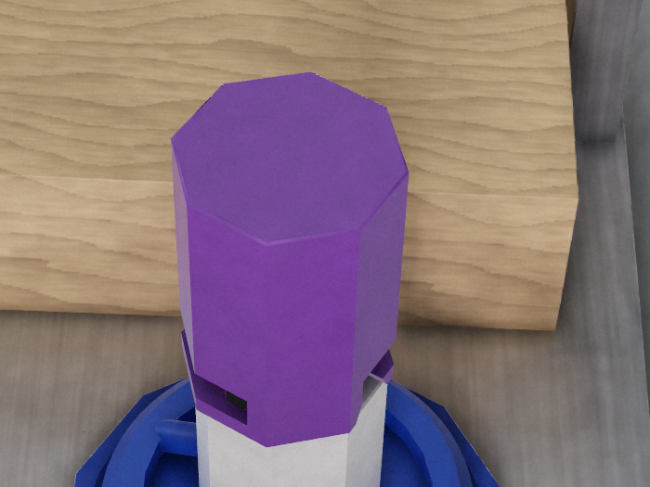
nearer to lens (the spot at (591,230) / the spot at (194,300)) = spot at (194,300)
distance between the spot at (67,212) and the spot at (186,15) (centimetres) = 4.2
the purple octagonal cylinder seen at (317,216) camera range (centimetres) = 23.6
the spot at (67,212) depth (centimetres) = 32.3
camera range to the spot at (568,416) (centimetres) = 33.0
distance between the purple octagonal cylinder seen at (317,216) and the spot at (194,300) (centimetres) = 2.3
